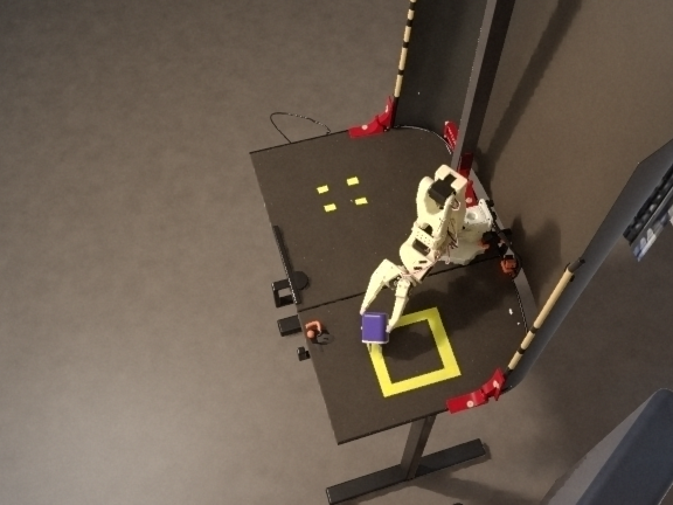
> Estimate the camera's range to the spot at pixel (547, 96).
Its depth is about 120 cm.
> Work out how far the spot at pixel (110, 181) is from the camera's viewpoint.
235 cm or so.
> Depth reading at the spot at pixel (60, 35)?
Roughly 266 cm.
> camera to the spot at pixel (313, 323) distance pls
The depth is 130 cm.
